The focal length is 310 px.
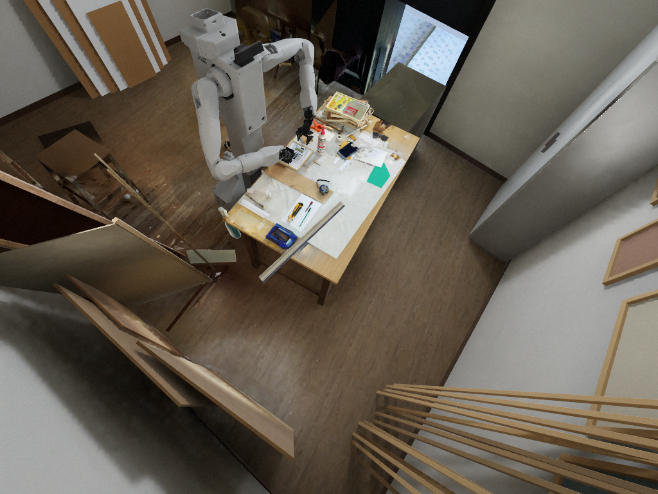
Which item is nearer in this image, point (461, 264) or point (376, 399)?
point (376, 399)

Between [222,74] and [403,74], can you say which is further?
[403,74]

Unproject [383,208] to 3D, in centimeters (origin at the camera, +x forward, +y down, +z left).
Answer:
(329.4, -41.9, -59.1)

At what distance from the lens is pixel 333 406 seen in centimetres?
238.3

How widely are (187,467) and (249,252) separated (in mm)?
1498

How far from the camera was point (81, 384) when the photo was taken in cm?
129.0

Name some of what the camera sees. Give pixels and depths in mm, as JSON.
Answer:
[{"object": "long thin straight strip", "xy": [268, 272], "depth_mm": 1867}, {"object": "large white sheet", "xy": [306, 200], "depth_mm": 2139}]

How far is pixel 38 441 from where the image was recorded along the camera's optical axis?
0.831 meters

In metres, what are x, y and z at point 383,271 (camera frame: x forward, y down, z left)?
(2.953, 0.239, -0.530)

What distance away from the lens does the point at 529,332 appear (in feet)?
6.117

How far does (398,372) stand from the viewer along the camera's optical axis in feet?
8.369

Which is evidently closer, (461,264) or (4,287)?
(4,287)

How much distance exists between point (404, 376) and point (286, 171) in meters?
1.900

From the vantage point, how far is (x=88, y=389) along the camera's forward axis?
130.5 cm

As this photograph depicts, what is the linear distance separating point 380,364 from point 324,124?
6.664ft

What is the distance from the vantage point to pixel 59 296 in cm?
209.1

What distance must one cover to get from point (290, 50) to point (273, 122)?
5.894ft

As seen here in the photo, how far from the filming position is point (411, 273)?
297.9 centimetres
